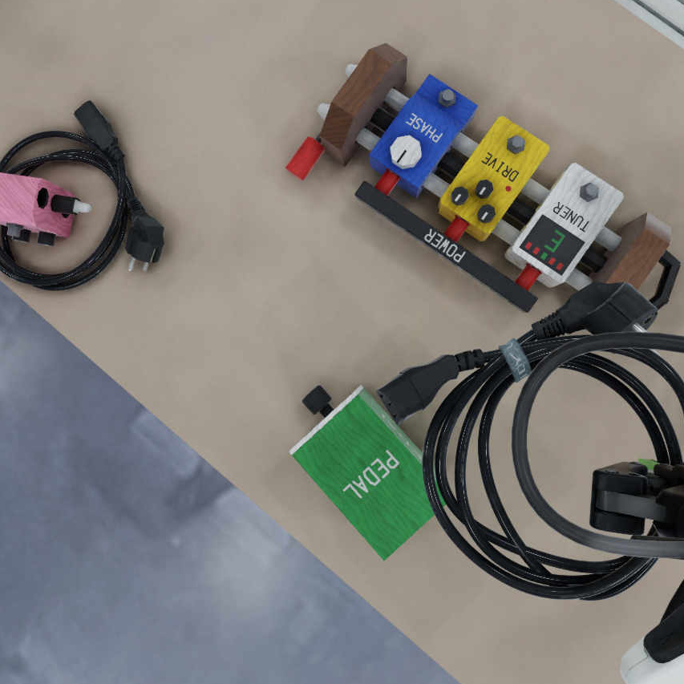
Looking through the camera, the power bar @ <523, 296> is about 0.608 metres away.
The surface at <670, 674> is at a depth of 0.225 metres.
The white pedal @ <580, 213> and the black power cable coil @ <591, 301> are 0.221 metres apart.
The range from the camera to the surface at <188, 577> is 1.570 metres.
